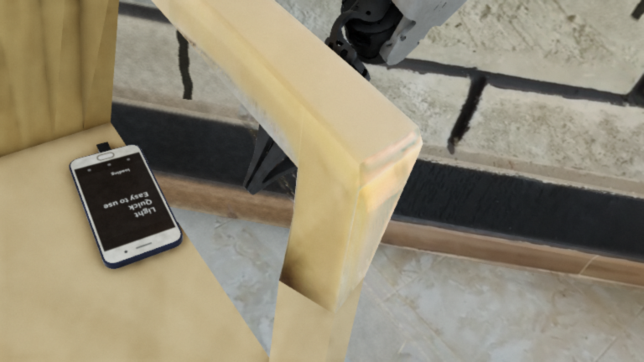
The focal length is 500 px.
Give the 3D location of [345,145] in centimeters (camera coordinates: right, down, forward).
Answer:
(1.3, -1.9, 26.6)

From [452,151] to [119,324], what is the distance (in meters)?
0.64

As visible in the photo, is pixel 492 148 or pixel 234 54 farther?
pixel 492 148

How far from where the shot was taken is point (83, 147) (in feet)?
1.81

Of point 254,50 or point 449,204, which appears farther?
point 449,204

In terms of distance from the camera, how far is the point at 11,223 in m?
0.48

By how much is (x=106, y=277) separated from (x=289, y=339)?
192mm

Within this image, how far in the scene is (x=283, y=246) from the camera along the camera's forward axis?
1.00 m

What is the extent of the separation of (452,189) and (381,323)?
0.916 ft

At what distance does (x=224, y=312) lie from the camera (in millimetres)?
444

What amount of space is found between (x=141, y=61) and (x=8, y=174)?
36.9cm

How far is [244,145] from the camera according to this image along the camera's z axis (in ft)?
3.00

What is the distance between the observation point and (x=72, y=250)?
0.47 m

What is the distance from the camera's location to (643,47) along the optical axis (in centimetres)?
70.6

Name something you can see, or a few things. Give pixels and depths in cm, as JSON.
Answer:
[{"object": "white smartphone", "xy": [125, 178], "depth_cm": 51.9}]

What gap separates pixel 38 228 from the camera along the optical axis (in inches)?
18.74

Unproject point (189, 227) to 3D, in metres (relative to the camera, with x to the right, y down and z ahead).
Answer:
(-0.266, 0.094, 1.005)

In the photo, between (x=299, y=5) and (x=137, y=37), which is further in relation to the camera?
(x=137, y=37)
